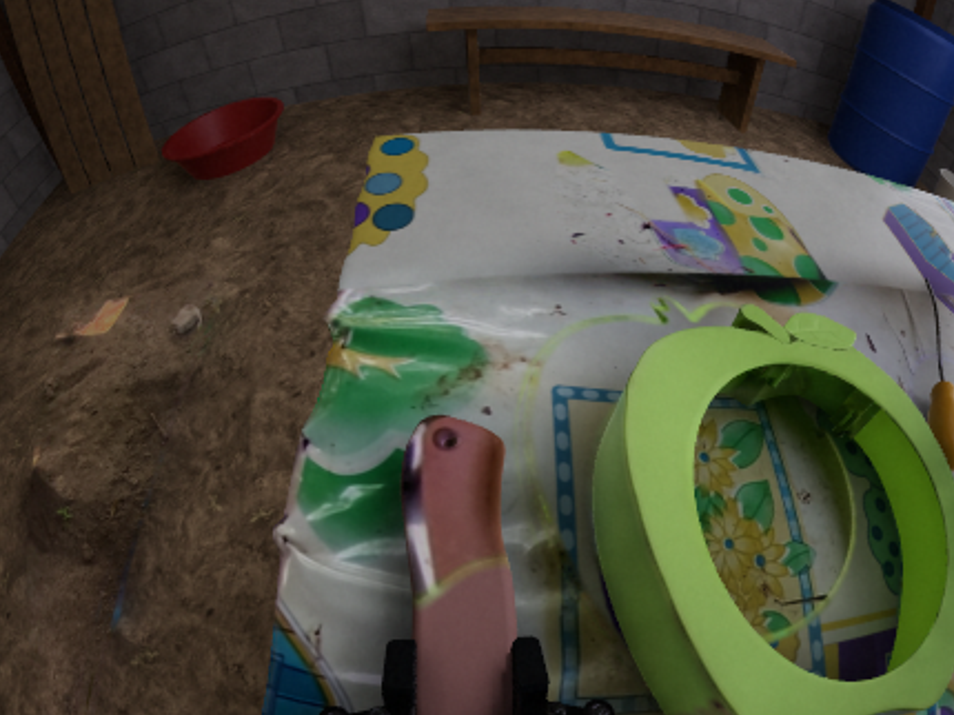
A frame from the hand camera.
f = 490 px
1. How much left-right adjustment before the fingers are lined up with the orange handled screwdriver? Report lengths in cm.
Right by 25.0 cm.
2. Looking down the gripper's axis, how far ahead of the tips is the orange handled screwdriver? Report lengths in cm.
4.4 cm.
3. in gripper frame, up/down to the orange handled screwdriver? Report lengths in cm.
Up by 5.0 cm.
